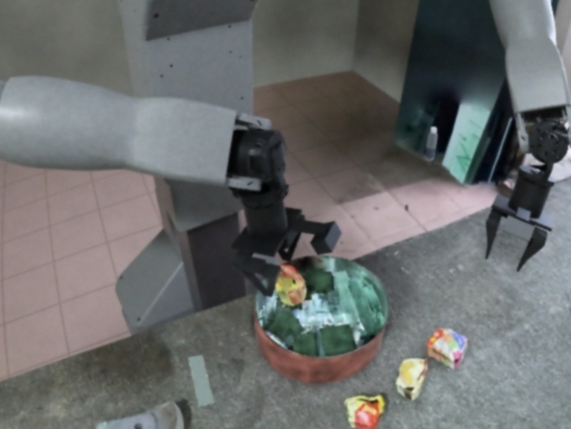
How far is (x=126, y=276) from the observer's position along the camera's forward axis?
134.5 centimetres

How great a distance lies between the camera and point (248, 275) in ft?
2.203

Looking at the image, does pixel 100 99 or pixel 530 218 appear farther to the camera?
pixel 530 218

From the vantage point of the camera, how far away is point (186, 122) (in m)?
0.520

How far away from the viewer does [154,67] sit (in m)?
0.687

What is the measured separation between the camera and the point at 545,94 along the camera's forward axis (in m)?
0.606

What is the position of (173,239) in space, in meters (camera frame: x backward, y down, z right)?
(-1.248, 0.065, -0.303)

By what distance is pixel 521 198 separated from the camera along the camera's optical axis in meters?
0.653

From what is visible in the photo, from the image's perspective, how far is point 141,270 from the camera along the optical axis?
1.322 metres

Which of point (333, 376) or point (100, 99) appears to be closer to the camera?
point (100, 99)

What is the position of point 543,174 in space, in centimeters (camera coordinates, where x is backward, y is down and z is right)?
(-61.1, -6.4, 37.4)

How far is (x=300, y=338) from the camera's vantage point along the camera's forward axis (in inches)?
29.10

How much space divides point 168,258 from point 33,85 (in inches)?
34.29

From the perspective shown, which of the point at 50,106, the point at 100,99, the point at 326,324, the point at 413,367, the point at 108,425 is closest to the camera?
the point at 50,106

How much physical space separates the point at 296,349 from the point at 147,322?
2.158 feet

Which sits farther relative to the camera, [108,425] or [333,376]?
[333,376]

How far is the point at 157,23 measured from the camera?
24.61 inches

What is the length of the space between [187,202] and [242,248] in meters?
0.269

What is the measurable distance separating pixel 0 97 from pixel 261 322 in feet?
1.794

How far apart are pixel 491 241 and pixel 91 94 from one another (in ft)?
2.006

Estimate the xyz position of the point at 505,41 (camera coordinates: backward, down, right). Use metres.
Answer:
(-0.664, -0.286, 0.345)

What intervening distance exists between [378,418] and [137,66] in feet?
2.204

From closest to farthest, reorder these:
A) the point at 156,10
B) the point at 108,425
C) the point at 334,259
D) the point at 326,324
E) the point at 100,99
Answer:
the point at 100,99 → the point at 156,10 → the point at 108,425 → the point at 326,324 → the point at 334,259
